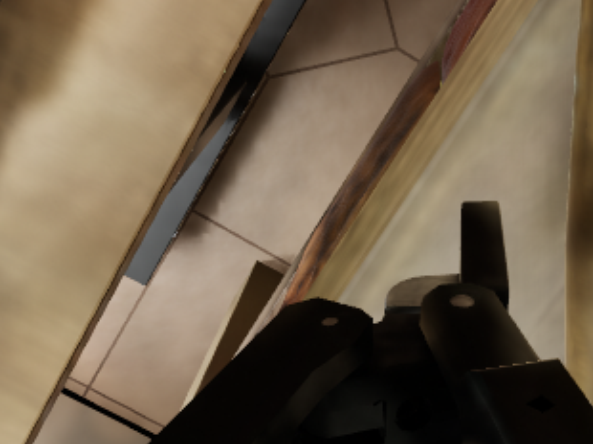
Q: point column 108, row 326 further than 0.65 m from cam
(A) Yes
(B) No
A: A
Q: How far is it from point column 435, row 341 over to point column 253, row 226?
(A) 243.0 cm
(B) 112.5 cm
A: B
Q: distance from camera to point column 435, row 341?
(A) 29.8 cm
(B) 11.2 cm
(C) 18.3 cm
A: B
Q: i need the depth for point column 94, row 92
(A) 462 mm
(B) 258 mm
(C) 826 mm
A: B
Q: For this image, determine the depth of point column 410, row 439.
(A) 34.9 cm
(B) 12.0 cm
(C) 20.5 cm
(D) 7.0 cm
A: B
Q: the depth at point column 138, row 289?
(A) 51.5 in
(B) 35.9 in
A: A
